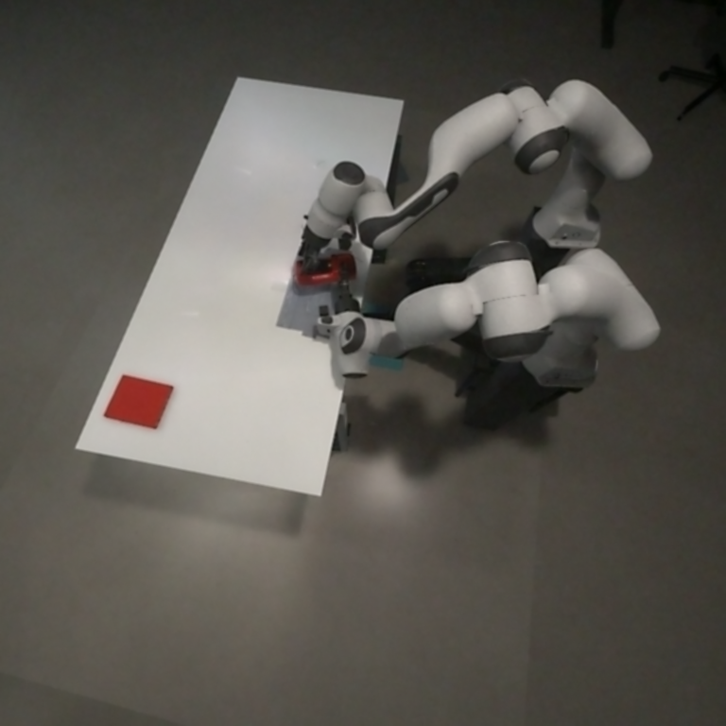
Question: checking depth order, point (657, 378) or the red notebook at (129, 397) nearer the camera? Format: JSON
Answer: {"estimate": "red notebook at (129, 397)"}

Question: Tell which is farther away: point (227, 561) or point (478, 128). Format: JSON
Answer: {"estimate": "point (227, 561)"}

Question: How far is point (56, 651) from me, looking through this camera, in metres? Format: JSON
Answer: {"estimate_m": 1.50}

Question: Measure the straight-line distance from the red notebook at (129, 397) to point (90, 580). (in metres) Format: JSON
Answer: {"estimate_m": 0.96}

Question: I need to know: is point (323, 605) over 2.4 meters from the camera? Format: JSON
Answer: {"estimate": false}

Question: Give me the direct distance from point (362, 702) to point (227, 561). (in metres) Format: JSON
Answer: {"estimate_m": 0.70}

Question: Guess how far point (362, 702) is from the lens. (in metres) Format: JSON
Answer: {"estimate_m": 1.46}

